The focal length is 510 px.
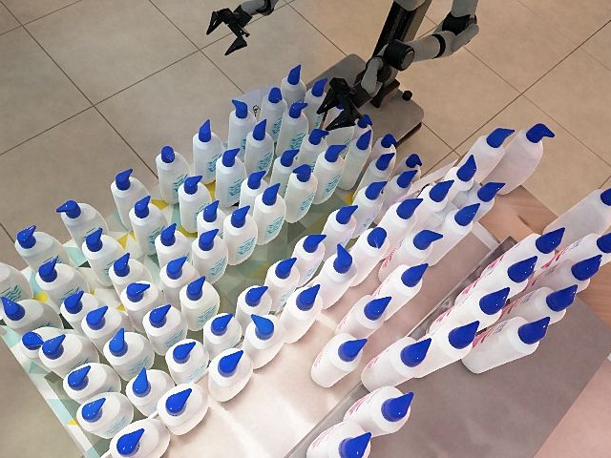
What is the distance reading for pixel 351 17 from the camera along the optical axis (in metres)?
2.79

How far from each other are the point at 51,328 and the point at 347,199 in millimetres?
924

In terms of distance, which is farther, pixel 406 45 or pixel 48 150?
pixel 48 150

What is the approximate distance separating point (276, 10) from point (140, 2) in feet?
2.33

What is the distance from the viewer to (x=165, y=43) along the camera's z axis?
248.6 centimetres

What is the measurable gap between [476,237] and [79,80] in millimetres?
1902

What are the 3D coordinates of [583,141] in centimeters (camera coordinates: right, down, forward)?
(142.8, -44.9, 267.1)

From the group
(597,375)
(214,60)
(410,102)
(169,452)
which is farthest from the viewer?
(214,60)

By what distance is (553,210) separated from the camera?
7.996ft

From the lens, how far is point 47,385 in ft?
4.02

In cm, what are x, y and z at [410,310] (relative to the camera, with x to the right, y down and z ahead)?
(25.4, 19.9, 124.6)

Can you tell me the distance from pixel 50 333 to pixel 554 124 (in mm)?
2564

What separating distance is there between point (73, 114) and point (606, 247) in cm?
208.7

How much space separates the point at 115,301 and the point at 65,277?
0.21m

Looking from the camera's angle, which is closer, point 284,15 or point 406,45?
point 406,45

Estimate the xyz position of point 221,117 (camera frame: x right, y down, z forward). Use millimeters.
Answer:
(-390, -519, 2344)

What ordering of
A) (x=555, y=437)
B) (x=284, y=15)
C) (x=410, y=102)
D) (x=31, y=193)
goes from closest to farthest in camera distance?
(x=555, y=437)
(x=31, y=193)
(x=410, y=102)
(x=284, y=15)

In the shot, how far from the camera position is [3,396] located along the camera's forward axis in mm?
1673

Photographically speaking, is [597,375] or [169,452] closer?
[169,452]

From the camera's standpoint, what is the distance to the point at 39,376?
4.033ft

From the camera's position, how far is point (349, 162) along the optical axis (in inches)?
59.40

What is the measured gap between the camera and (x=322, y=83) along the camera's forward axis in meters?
1.50

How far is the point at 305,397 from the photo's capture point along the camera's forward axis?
1.11 m
